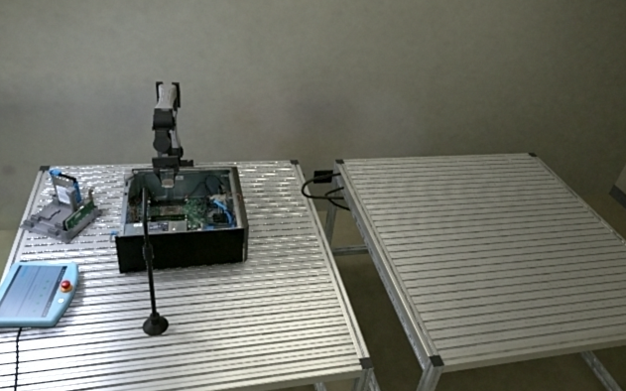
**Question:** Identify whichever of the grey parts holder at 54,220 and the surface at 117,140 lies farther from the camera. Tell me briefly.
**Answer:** My answer is the surface at 117,140.

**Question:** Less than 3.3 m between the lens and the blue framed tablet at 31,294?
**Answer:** Yep.

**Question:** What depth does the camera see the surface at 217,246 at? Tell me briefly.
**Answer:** About 1.87 m from the camera.

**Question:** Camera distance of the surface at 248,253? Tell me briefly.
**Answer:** 1.99 m or so.

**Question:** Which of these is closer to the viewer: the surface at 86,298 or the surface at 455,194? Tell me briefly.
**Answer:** Should be the surface at 86,298.

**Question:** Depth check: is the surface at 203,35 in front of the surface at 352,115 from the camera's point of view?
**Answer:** Yep.

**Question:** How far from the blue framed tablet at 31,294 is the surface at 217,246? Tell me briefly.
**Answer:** Just about 0.61 m.

